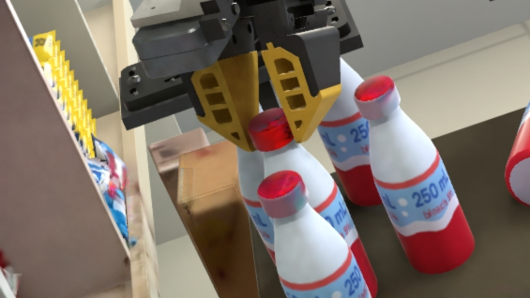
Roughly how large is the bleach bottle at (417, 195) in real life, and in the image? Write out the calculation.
True size ≈ 13.3 cm
Endpoints: (369, 77), (448, 270)
Size in the image = √((448 − 369)² + (270 − 77)²) = 209 px
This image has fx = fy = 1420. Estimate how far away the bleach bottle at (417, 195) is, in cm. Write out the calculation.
Distance from the camera = focal length × true size ÷ size in the image = 1420 × 13.3 ÷ 209 = 90.4 cm
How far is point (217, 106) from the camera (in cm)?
82.0
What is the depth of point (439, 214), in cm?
86.5
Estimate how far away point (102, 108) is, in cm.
224.4
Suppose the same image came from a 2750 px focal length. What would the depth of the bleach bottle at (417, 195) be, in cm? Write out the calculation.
Distance from the camera = focal length × true size ÷ size in the image = 2750 × 13.3 ÷ 209 = 175.0 cm
